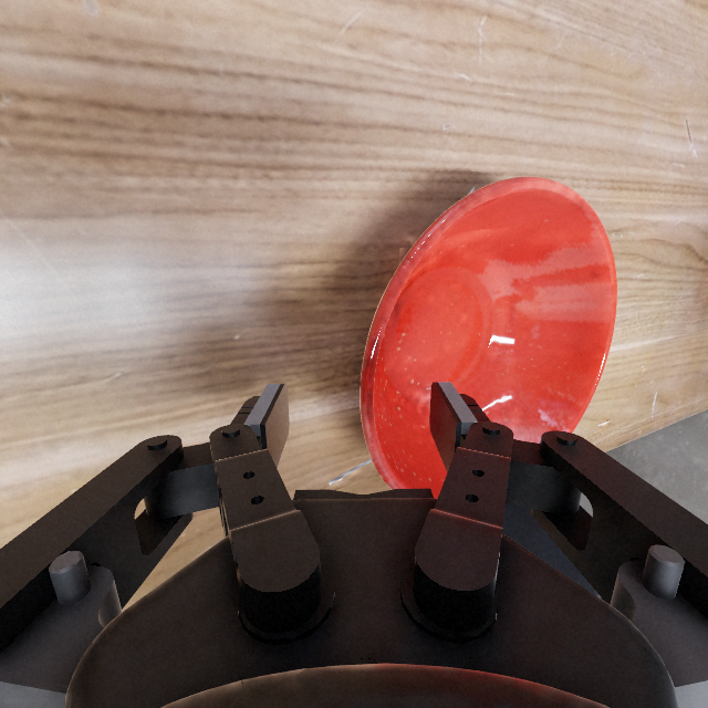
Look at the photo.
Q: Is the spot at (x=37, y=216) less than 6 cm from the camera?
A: No.
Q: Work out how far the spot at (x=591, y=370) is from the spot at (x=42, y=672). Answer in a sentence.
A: The direct distance between the spot at (x=591, y=370) and the spot at (x=42, y=672) works out to 255 mm.
